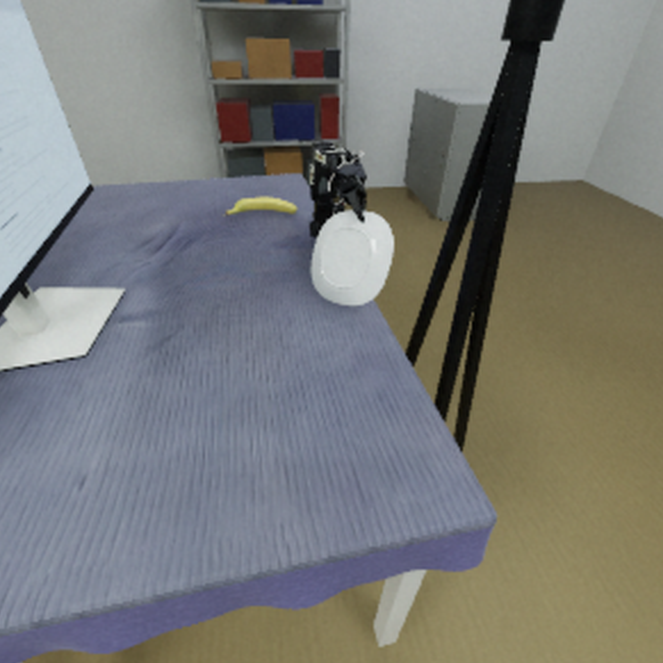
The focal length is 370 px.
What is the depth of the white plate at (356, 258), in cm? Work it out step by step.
Physical size ≈ 18.3 cm
Edge pixels: (347, 304), (357, 216)
Apparent size = √((357 - 347)² + (304 - 216)²) = 89 px
Depth = focal length · physical size / apparent size = 370 · 18.3 / 89 = 76.1 cm
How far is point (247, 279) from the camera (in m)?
0.887
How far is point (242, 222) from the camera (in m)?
1.158
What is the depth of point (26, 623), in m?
0.368
